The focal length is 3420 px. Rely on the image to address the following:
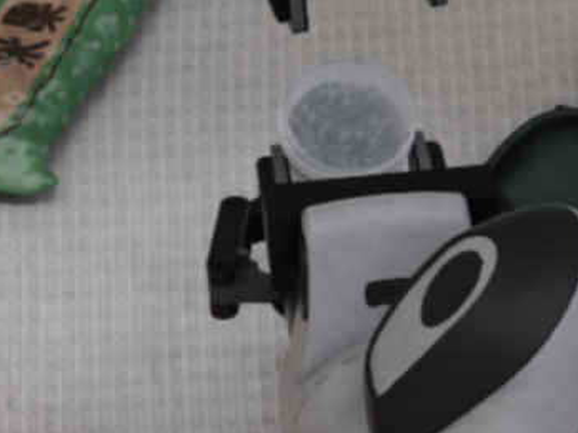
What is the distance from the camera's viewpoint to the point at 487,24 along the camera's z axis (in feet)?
5.457

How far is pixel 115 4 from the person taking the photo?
5.381 ft

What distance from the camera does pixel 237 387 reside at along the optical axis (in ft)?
5.177

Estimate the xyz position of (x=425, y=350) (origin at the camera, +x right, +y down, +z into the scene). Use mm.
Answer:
(48, 48, 1215)

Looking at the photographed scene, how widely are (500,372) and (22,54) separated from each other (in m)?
0.490

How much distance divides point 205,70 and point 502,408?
486 mm

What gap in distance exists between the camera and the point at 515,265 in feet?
3.956

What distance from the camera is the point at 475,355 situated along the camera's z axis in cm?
120.1

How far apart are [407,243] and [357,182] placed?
4.8 cm

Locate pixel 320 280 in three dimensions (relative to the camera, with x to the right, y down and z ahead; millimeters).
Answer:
(12, 24, 1303)

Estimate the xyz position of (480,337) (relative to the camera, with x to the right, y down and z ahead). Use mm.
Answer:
(67, 42, 1200)

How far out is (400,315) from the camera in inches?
49.07

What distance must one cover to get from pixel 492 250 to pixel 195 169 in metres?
0.426

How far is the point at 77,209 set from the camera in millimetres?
1618

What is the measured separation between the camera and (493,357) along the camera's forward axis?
3.929ft

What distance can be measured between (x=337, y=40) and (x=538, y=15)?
99 millimetres

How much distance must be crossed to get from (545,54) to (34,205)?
258 millimetres

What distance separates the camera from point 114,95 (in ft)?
5.398
